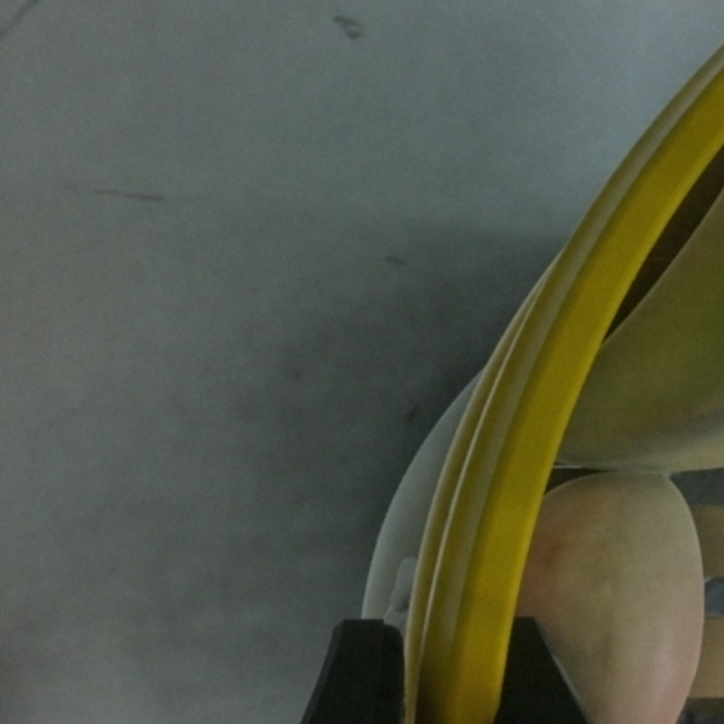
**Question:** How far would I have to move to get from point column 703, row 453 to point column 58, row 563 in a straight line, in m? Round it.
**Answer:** ~0.22 m

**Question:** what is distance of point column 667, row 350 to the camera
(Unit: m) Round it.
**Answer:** ~0.10 m

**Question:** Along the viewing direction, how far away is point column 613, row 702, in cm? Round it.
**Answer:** ~9 cm

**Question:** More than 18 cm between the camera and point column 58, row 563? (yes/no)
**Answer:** yes

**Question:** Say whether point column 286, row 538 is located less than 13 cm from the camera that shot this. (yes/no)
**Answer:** no

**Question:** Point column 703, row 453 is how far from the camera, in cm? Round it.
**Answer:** ~10 cm

